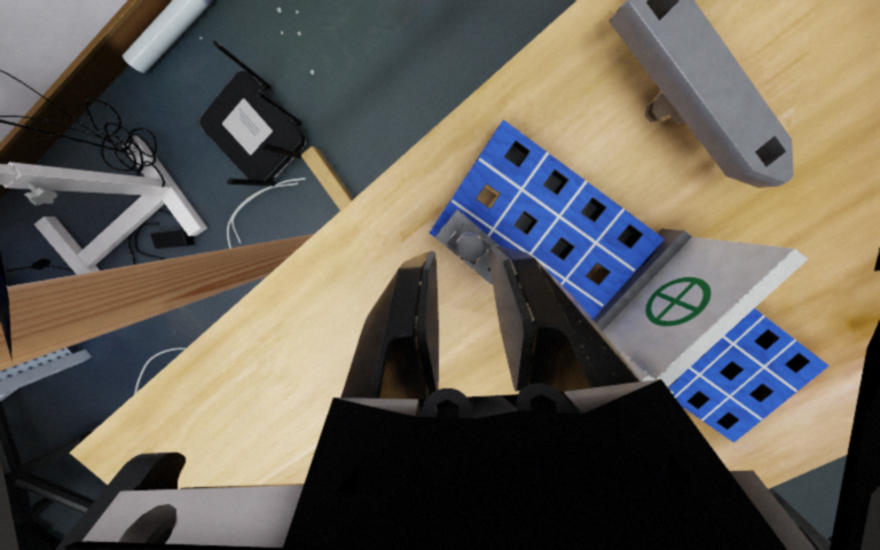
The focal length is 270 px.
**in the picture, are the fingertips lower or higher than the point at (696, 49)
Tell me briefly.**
The fingertips are lower in the picture.

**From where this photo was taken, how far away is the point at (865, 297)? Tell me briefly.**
Approximately 138 mm.

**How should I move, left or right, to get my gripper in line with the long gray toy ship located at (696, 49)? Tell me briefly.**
Right for the long gray toy ship located at (696, 49).

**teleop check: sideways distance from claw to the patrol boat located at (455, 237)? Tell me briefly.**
2 mm left.

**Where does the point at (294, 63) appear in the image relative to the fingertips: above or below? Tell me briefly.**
The point at (294, 63) appears above the fingertips in the image.

